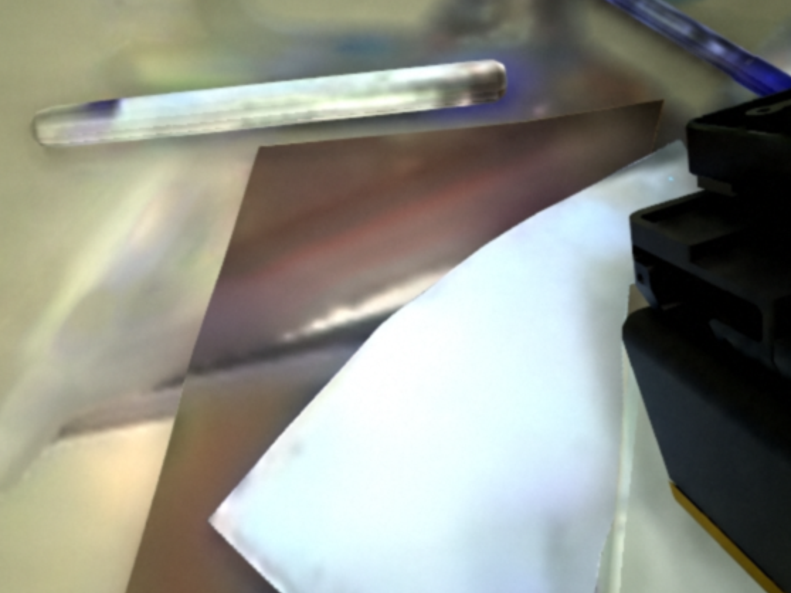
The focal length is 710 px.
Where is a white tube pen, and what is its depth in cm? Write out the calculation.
Location: (251, 114)
Opposite edges: (170, 114), (505, 79)
Span in pixels = √((505 − 170)² + (114 − 79)²) = 337 px
Real span ≈ 11.2 cm
Distance from the camera = focal length × real span ÷ span in pixels = 710 × 11.2 ÷ 337 = 23.6 cm
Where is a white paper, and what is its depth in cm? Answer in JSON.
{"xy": [437, 454], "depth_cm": 18.8}
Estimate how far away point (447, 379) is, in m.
0.195
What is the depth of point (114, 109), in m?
0.237
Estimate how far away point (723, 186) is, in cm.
12.9
